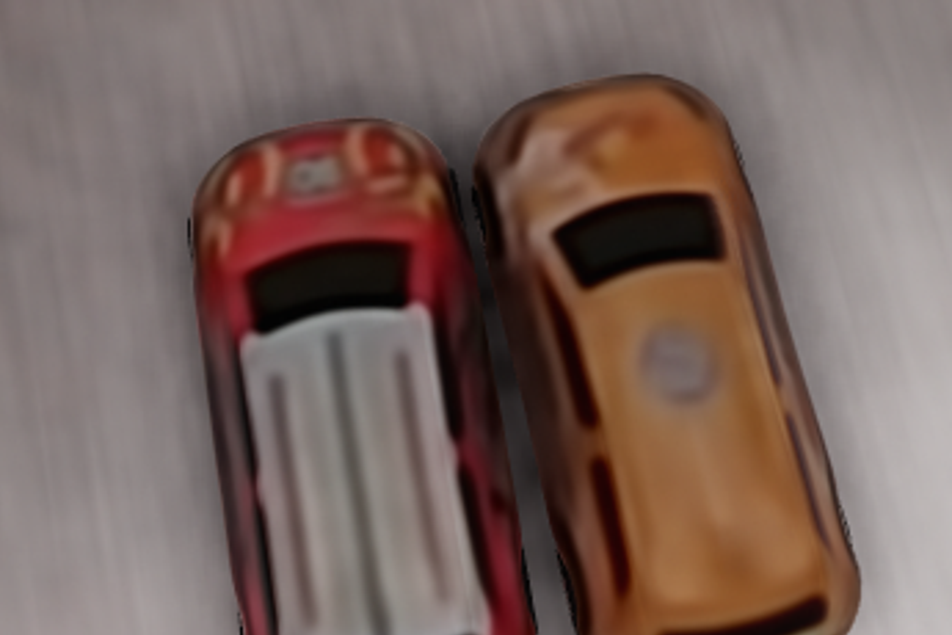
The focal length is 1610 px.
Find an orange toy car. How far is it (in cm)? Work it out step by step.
Location: (597, 244)
Edges: (526, 414), (794, 346)
Apparent span = sqrt((794 - 526)^2 + (414 - 346)^2) = 276 px
True span ≈ 2.8 cm
Distance = focal length * true span / apparent span = 1610 * 2.8 / 276 = 16.3 cm
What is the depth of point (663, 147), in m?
0.17
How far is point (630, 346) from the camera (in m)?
0.15
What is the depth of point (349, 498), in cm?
14.9
